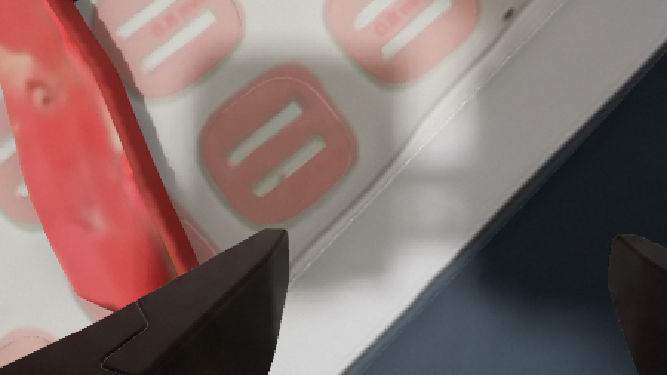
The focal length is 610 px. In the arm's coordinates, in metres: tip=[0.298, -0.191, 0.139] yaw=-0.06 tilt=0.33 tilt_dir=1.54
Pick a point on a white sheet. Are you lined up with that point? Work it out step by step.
White sheet: pixel (317, 347)
Where the gripper would land: (430, 210)
Offset right in the image ≈ -0.034 m
Offset up in the image ≈ -0.042 m
Image right, in the arm's axes = (cos(yaw), sin(yaw)) = (cos(-0.06), sin(-0.06)) = (0.998, -0.060)
Image up, in the arm's axes = (-sin(yaw), cos(yaw)) = (0.060, 0.998)
Move = offset right × image right + offset up × image up = -0.034 × (0.998, -0.060) + (-0.042) × (0.060, 0.998) = (-0.036, -0.040) m
Goal = tip + move = (0.298, -0.191) + (-0.036, -0.040) = (0.262, -0.231) m
Length of the move = √((-0.036)² + (-0.040)²) = 0.054 m
Lined up (within 0.02 m)? 0.054 ≥ 0.02, so no
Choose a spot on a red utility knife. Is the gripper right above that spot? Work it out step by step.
Red utility knife: pixel (122, 212)
Where the gripper would land: (430, 210)
Offset right in the image ≈ -0.084 m
Offset up in the image ≈ 0.000 m
Image right, in the arm's axes = (cos(yaw), sin(yaw)) = (cos(-0.06), sin(-0.06)) = (0.998, -0.060)
Image up, in the arm's axes = (-sin(yaw), cos(yaw)) = (0.060, 0.998)
Move = offset right × image right + offset up × image up = -0.084 × (0.998, -0.060) + 0.000 × (0.060, 0.998) = (-0.084, 0.005) m
Goal = tip + move = (0.298, -0.191) + (-0.084, 0.005) = (0.214, -0.186) m
Length of the move = √((-0.084)² + 0.005²) = 0.084 m
Lined up (within 0.02 m)? 0.084 ≥ 0.02, so no
